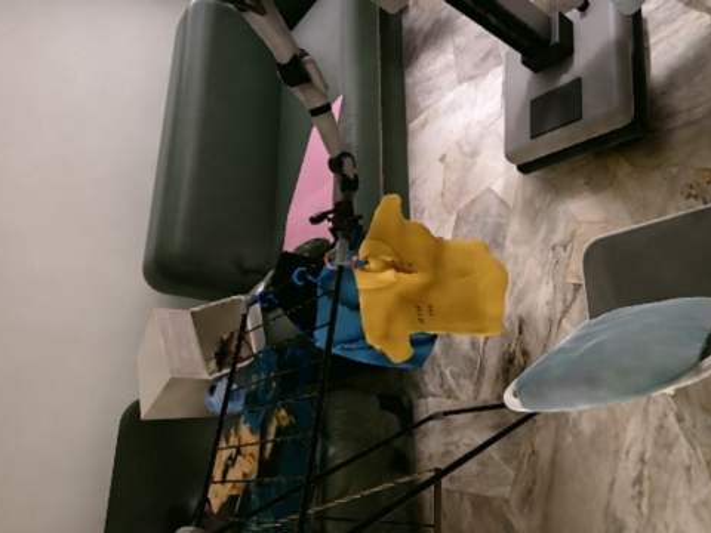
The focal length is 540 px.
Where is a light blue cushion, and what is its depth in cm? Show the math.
Location: (646, 357)
Edge pixels: (519, 375), (709, 337)
Size in pixels = √((709 − 519)² + (375 − 337)²) = 194 px
Actual size ≈ 29.9 cm
Depth = focal length × actual size ÷ size in pixels = 540 × 29.9 ÷ 194 = 83.2 cm
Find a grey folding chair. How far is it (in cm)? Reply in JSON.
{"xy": [613, 261], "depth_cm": 125.1}
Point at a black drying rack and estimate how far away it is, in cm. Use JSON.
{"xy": [305, 489], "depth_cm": 113.3}
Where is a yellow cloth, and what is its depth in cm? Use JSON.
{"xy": [436, 282], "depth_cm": 168.2}
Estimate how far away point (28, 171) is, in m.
2.491
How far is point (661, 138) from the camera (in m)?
1.687
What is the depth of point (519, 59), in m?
1.963
